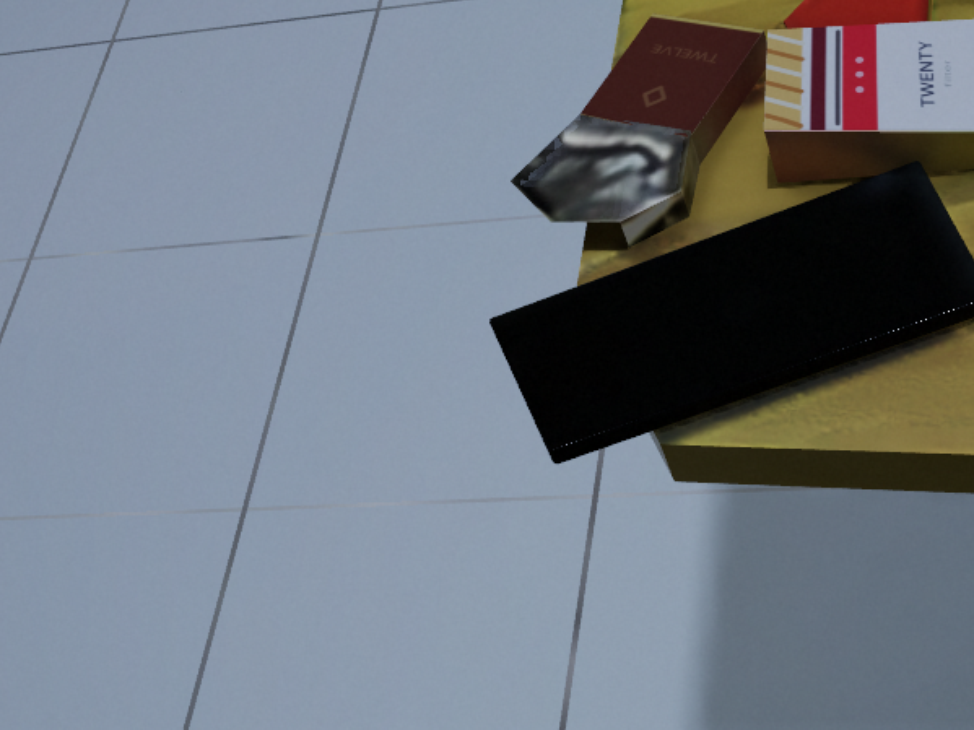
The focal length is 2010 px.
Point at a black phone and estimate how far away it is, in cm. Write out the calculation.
Location: (841, 296)
Endpoints: (522, 396), (960, 234)
Apparent span = sqrt((960 - 522)^2 + (396 - 234)^2) = 467 px
Real span: about 17.9 cm
Distance = focal length * real span / apparent span = 2010 * 17.9 / 467 = 77.0 cm
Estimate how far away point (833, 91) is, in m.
0.805
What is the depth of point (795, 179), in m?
0.817
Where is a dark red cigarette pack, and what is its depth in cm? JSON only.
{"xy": [604, 166], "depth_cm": 83.1}
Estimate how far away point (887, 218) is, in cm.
78.1
